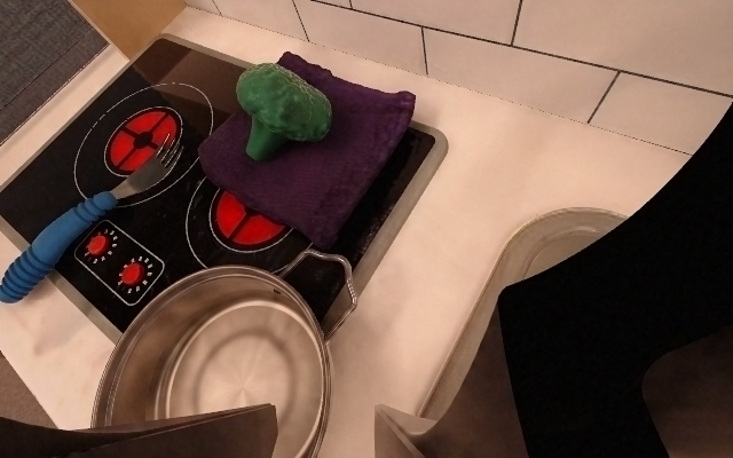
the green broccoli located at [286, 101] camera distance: 14.7 cm
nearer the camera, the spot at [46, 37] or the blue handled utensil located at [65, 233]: the blue handled utensil located at [65, 233]
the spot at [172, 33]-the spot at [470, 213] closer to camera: the spot at [470, 213]
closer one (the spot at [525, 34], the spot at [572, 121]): the spot at [525, 34]
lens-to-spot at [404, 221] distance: 17.8 cm
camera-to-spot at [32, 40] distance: 31.9 cm
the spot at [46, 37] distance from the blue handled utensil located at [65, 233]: 26.8 cm
